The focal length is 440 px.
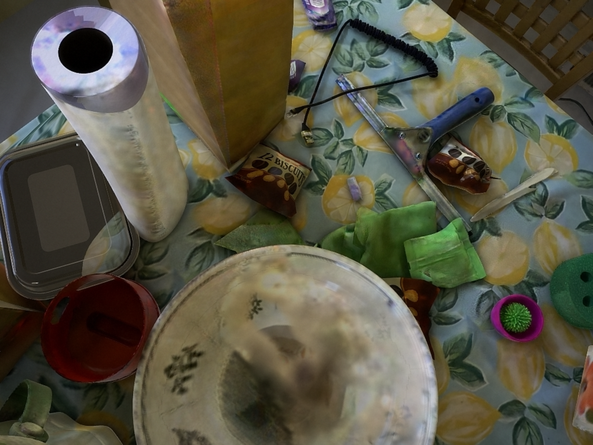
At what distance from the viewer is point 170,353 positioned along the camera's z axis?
51.6 centimetres

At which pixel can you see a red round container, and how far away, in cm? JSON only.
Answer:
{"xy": [103, 345], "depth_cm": 53.9}

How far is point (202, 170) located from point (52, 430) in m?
0.35

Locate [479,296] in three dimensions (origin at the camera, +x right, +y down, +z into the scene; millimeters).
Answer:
(245, 99, 594)

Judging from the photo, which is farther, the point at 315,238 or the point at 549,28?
the point at 549,28

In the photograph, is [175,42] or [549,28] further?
[549,28]

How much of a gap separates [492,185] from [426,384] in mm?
305

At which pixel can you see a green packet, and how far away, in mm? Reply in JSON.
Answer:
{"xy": [449, 246], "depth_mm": 583}

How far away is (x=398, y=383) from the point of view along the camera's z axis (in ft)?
1.73

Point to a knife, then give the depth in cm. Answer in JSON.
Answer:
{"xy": [537, 178], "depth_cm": 63.9}

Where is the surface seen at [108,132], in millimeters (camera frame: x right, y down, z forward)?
(-154, -73, 362)

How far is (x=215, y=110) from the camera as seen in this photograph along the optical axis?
19.46 inches

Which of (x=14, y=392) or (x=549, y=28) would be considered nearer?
(x=14, y=392)

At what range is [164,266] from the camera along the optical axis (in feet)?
1.90

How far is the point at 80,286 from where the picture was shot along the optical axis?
52.9cm

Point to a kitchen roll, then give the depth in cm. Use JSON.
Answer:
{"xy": [79, 59], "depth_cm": 37.9}

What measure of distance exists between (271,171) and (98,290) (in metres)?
0.27

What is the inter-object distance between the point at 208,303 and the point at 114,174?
19.1 centimetres

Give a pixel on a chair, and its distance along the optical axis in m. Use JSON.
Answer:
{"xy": [577, 15], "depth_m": 0.883}

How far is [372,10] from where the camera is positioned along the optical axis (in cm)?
70.5

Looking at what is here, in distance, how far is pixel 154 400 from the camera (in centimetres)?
49.4

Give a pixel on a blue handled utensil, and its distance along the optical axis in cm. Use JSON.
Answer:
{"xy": [413, 145], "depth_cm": 62.5}

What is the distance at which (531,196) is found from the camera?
63.5 cm
